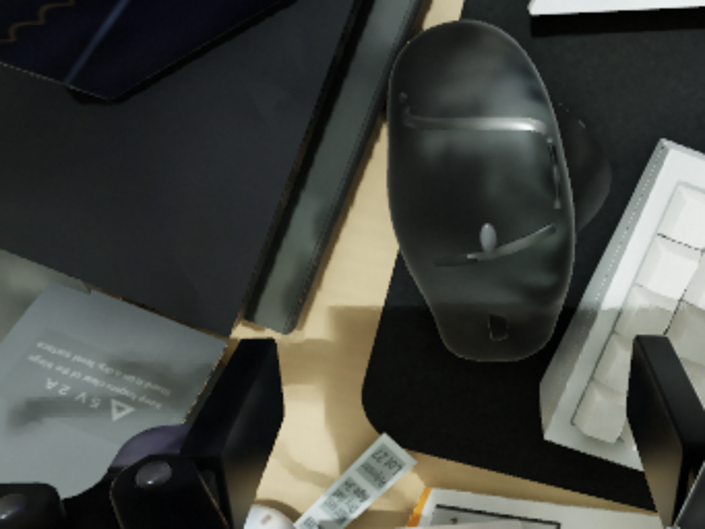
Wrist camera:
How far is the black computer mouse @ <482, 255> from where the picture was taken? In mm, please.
211
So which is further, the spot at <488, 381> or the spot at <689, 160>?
spot at <488, 381>
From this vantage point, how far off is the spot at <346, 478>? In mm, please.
310
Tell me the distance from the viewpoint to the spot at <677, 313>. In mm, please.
224
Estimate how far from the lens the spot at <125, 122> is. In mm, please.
235
